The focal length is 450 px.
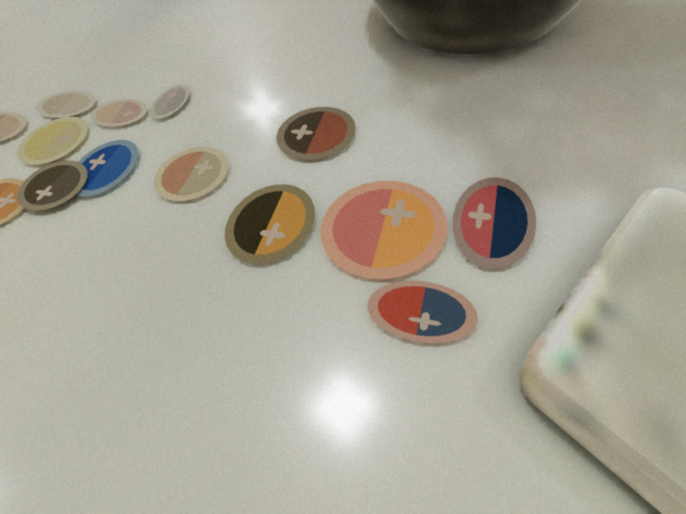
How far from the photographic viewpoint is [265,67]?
0.364 m

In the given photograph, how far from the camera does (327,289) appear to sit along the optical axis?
23.2 cm

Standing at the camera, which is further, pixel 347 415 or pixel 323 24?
pixel 323 24

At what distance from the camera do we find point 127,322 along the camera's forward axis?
0.236 metres

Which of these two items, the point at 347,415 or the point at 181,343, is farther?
the point at 181,343

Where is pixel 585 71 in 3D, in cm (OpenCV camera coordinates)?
(16.5, -12.6, 30.8)

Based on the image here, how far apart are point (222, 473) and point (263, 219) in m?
0.135

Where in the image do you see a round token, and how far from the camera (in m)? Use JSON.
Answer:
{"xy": [185, 171], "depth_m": 0.297}

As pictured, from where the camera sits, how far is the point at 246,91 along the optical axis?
1.139 feet

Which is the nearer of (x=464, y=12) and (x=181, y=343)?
(x=181, y=343)

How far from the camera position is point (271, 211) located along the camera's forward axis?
266mm

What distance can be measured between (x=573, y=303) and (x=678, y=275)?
0.046 metres

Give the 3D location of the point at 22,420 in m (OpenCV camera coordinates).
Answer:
(-0.150, 0.077, 0.212)

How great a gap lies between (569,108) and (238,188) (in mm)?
217

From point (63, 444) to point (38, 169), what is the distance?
0.204 m

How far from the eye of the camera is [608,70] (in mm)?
306

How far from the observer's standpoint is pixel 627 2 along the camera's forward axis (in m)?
0.351

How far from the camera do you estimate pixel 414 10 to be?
1.000 feet
